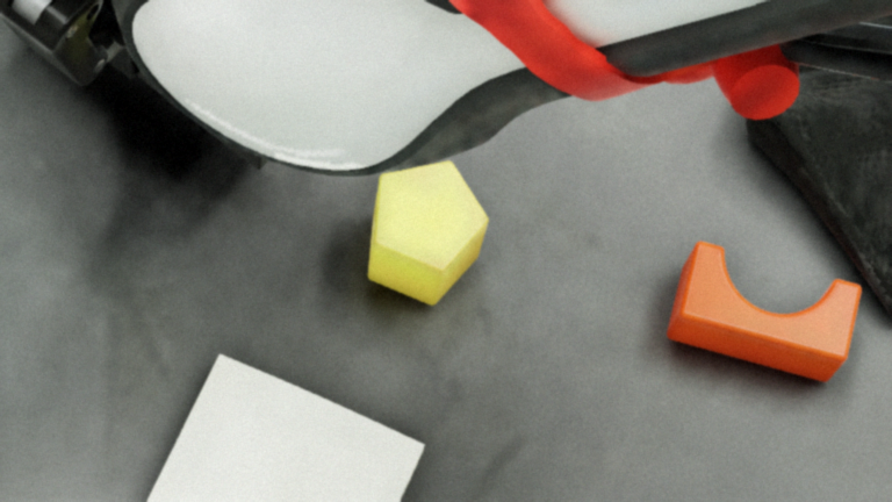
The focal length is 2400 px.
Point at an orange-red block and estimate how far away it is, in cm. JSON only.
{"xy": [721, 330], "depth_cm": 84.0}
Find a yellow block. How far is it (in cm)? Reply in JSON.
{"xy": [431, 200], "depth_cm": 83.2}
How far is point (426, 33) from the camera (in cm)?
47.2
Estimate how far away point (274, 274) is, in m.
0.86
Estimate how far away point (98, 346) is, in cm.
84.7
